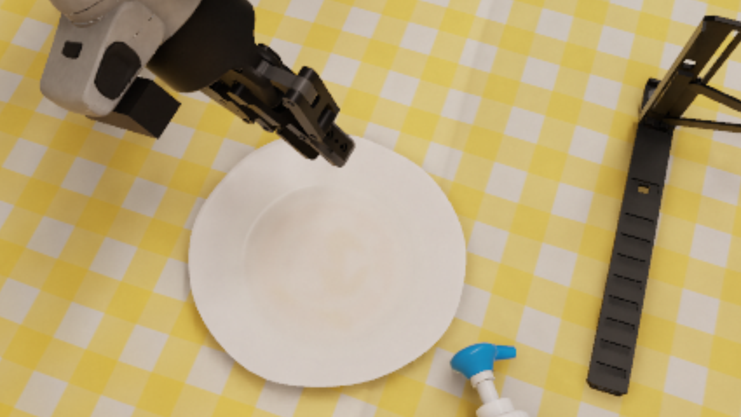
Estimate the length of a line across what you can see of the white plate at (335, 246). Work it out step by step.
Real size ≈ 20.6 cm
Edges: (188, 268), (465, 254)
Apparent size = sqrt((465 - 188)^2 + (268 - 254)^2) = 277 px
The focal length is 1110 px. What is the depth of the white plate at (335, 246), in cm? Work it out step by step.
Distance from the camera = focal length * real size / apparent size = 1110 * 20.6 / 277 = 82.5 cm
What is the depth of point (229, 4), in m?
0.676
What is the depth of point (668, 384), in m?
0.793
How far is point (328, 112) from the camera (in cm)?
72.1
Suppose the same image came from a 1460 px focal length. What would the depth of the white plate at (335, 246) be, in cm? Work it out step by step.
Distance from the camera = focal length * real size / apparent size = 1460 * 20.6 / 277 = 108.6 cm
